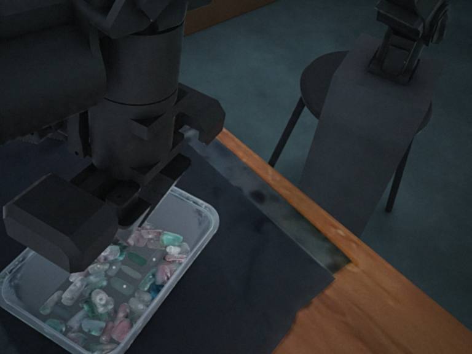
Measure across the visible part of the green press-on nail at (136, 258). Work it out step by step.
Real size ≈ 2.0 cm
Opposite edges: (127, 253), (145, 263)
Size in pixels = √((145 − 127)² + (263 − 253)²) = 21 px
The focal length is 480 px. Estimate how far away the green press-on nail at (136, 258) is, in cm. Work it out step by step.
Depth = focal length × real size ÷ size in pixels = 480 × 2.0 ÷ 21 = 45.7 cm
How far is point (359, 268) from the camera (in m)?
0.475
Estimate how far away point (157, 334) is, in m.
0.409
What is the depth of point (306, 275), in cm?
46.3
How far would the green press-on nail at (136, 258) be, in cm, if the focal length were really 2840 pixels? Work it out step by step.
Depth = focal length × real size ÷ size in pixels = 2840 × 2.0 ÷ 21 = 270.5 cm
